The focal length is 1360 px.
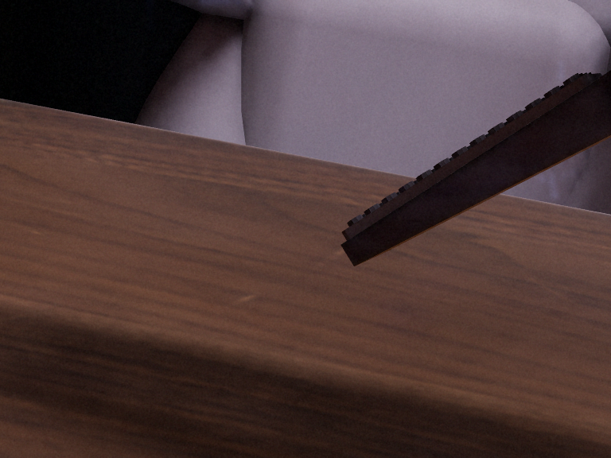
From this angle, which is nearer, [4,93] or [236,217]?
[236,217]

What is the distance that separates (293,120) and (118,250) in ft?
1.08

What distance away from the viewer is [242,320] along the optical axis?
0.35 metres

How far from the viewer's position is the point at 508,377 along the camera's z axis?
13.25 inches

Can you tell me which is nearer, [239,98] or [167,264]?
[167,264]

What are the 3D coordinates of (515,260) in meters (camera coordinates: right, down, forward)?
(0.060, 0.009, 0.387)

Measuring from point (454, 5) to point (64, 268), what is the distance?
0.36 metres

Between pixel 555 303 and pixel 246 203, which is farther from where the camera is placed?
pixel 246 203

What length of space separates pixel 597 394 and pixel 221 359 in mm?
93

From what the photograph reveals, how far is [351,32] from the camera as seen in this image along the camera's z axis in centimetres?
67.7

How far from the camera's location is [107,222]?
1.248 ft

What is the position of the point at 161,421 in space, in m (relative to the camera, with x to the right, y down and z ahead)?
(-0.032, 0.043, 0.307)

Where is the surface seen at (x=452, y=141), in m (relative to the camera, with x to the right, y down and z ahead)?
(0.073, -0.043, 0.679)

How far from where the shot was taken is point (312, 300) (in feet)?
1.17

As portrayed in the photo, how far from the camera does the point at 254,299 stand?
35.5 cm

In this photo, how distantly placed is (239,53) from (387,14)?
3.24 inches

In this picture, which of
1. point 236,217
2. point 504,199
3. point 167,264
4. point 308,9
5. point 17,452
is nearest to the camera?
point 17,452

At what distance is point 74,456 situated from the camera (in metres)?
0.29

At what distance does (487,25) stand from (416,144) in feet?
0.22

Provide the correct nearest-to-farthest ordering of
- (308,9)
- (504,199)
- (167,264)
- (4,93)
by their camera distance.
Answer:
(167,264) < (504,199) < (308,9) < (4,93)

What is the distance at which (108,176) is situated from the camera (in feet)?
1.32

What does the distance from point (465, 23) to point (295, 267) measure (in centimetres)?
33.1

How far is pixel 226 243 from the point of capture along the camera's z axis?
0.38 meters
